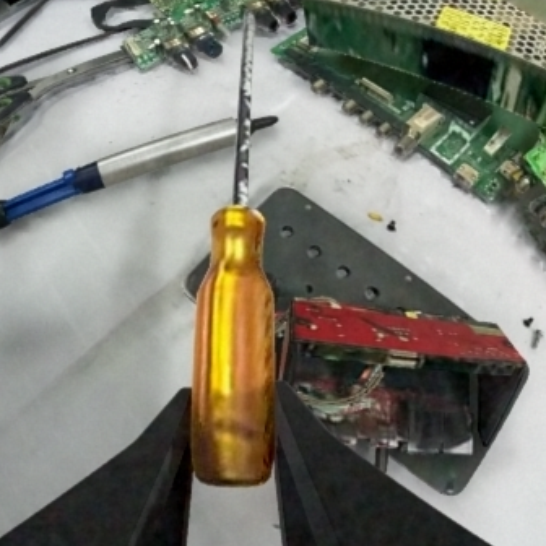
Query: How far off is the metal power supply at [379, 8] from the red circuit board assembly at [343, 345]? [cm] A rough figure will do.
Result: ~19 centimetres.
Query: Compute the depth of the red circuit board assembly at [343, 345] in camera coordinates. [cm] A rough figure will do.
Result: ~14 centimetres.
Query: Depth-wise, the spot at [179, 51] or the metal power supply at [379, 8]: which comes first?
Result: The metal power supply at [379, 8].
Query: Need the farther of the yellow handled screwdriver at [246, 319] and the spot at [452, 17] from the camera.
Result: The spot at [452, 17].
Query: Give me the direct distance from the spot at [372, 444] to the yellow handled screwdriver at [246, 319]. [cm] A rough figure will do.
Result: ~10 centimetres.
